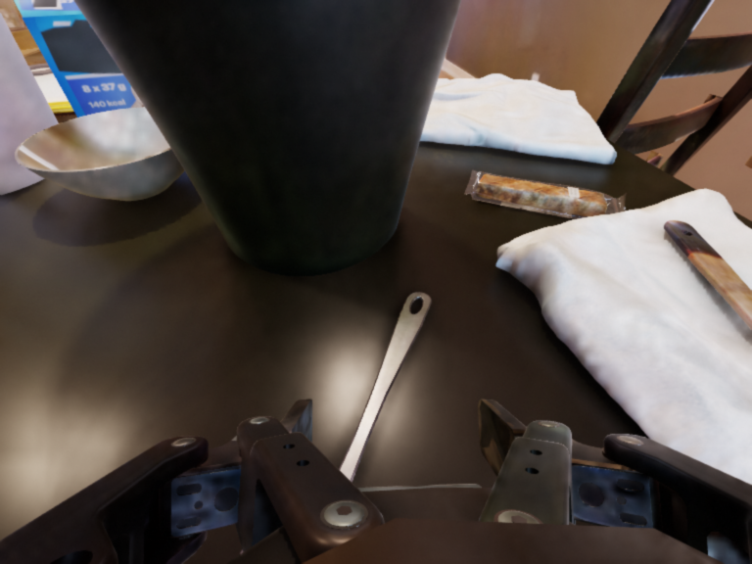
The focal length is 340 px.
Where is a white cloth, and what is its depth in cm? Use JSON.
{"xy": [456, 102], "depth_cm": 53.4}
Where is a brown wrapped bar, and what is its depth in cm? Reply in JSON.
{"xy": [570, 200], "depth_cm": 33.8}
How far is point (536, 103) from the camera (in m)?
0.491
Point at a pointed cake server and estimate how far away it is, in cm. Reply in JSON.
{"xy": [362, 433], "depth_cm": 19.2}
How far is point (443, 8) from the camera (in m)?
0.182
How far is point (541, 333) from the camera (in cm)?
24.7
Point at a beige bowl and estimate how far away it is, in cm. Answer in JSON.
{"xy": [128, 159], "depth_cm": 41.4}
